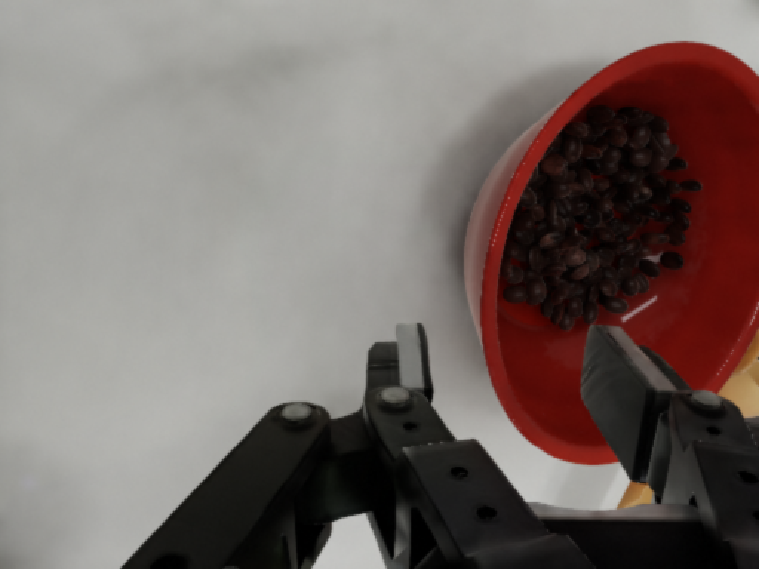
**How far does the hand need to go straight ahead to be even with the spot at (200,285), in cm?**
5.8 cm.

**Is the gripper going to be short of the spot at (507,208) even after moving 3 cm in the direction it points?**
Yep.

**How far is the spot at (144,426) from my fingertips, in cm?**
13.4 cm.

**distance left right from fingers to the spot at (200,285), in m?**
Left 0.094 m.

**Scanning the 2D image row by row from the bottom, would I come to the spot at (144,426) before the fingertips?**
Yep.

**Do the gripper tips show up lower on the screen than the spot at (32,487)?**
Nope.

